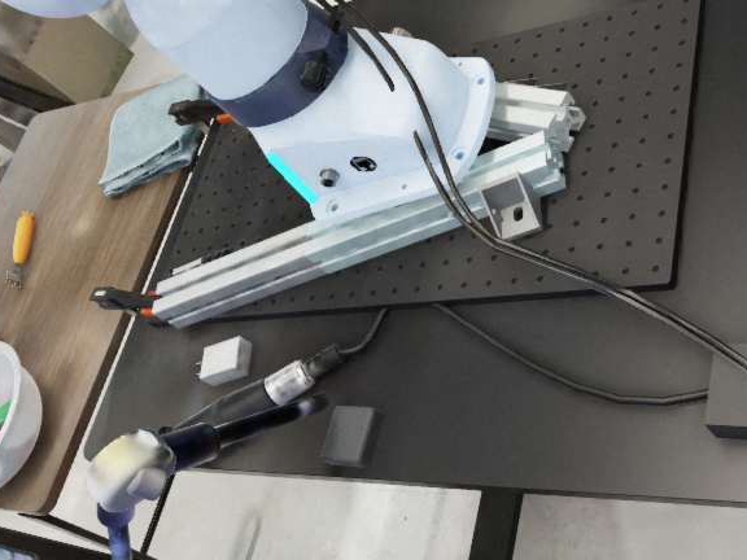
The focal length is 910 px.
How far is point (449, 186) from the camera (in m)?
0.741
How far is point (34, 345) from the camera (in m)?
1.182
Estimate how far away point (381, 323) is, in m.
0.844
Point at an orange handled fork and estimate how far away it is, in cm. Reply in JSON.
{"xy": [23, 246], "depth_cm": 129.1}
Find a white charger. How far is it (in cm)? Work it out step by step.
Position in the image: (223, 357)
Opposite edges: (201, 369), (251, 353)
Span in pixels = sqrt((251 - 201)^2 + (369 - 353)^2) = 52 px
Actual span ≈ 5.3 cm
Depth = focal length * actual span / span in pixels = 910 * 5.3 / 52 = 92.8 cm
